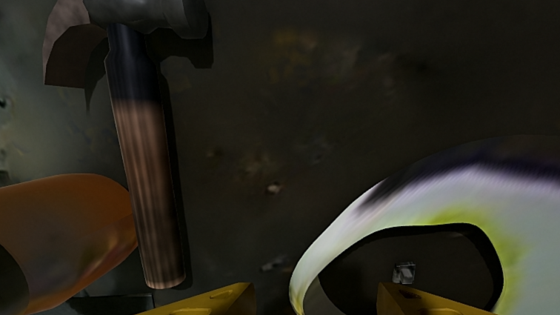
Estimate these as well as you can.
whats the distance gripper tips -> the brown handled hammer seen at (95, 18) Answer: 18.6 centimetres
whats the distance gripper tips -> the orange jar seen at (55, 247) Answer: 14.3 centimetres
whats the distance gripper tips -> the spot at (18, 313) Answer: 15.4 centimetres
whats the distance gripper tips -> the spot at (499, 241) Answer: 14.4 centimetres
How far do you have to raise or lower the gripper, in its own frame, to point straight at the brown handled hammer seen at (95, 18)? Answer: 10.8 centimetres up
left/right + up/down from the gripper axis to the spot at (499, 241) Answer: 12.3 centimetres right, 2.3 centimetres down
